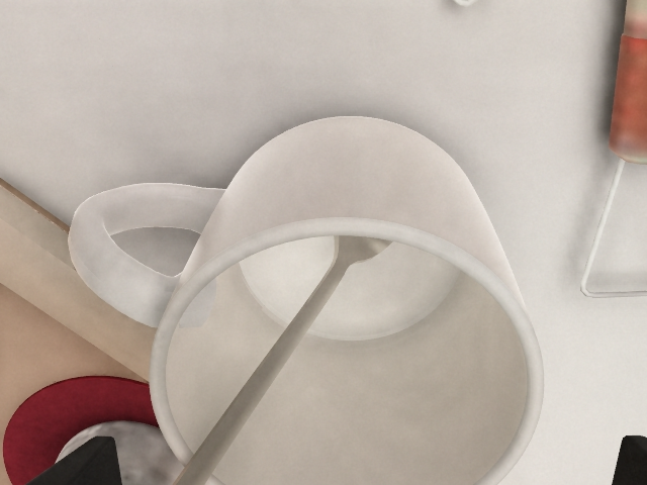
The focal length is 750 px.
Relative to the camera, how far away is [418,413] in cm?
22.2

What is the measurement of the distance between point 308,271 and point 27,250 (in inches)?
3.55

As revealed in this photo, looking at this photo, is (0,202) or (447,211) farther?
(0,202)

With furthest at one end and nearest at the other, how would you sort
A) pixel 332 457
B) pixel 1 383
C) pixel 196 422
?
pixel 1 383 → pixel 332 457 → pixel 196 422

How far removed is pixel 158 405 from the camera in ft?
0.575

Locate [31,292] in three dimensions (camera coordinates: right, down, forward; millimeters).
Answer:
(-96, 16, 246)

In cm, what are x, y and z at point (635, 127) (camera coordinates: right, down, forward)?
(8.9, -3.3, 21.5)

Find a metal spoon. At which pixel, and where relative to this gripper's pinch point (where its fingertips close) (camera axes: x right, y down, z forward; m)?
(245,403), offset (-0.026, 0.007, 0.077)

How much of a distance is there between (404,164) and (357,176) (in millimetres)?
19

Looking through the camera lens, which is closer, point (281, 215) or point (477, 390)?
point (281, 215)

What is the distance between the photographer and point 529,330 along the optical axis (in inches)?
6.36

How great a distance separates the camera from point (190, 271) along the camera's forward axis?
0.166 meters

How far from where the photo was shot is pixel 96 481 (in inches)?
4.10

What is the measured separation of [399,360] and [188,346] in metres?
0.080

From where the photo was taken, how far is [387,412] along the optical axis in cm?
22.9

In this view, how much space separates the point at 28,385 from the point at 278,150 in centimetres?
14.7

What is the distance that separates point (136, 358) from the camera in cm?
25.6

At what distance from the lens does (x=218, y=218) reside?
0.184 meters
